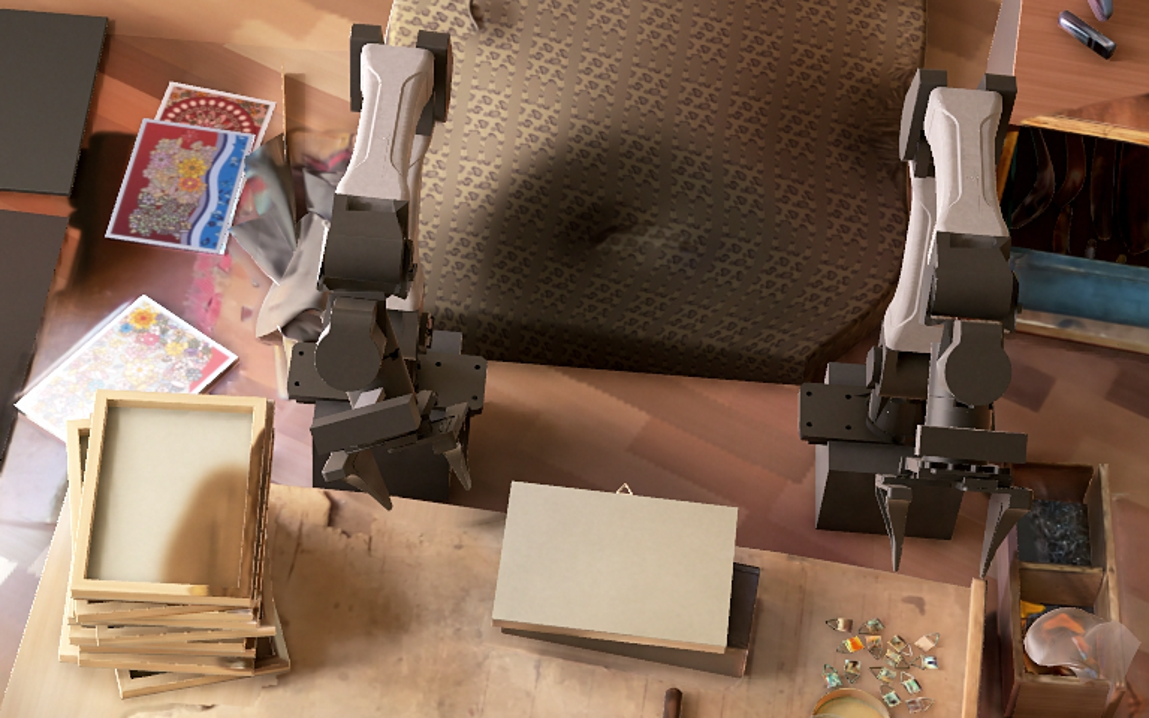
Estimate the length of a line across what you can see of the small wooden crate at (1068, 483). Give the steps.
True size ~ 12.3 cm
Edge pixels: (998, 592), (1118, 587)
Size in pixels = sqrt((1118 - 998)**2 + (592 - 587)**2) = 120 px
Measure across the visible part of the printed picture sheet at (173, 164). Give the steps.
True size ~ 13.6 cm
Edge pixels: (133, 151), (243, 188)
Size in pixels = sqrt((243 - 133)**2 + (188 - 151)**2) = 116 px
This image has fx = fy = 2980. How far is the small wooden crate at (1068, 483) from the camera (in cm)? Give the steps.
Depth = focal length * true size / size in pixels = 2980 * 12.3 / 120 = 305.4 cm
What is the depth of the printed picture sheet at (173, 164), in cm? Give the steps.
Depth = focal length * true size / size in pixels = 2980 * 13.6 / 116 = 349.4 cm
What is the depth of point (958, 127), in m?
2.682
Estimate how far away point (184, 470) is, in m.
2.736
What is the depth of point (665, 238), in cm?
324.4
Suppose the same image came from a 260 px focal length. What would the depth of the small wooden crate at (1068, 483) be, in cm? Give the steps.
Depth = focal length * true size / size in pixels = 260 * 12.3 / 120 = 26.6 cm
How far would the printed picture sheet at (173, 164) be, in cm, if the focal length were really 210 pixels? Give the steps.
Depth = focal length * true size / size in pixels = 210 * 13.6 / 116 = 24.6 cm
